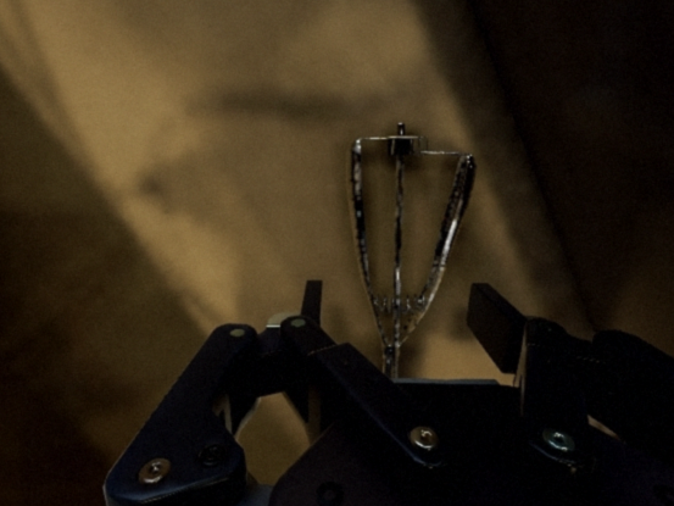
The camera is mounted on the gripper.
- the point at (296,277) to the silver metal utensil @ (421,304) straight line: 7.4 centimetres
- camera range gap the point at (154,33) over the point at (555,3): 5.3 centimetres
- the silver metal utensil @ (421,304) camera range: 20.3 centimetres
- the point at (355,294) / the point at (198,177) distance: 11.1 centimetres
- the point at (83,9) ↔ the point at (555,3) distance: 20.0 centimetres
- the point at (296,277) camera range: 21.0 centimetres
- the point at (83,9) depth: 16.4 centimetres
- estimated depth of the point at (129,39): 16.8 centimetres
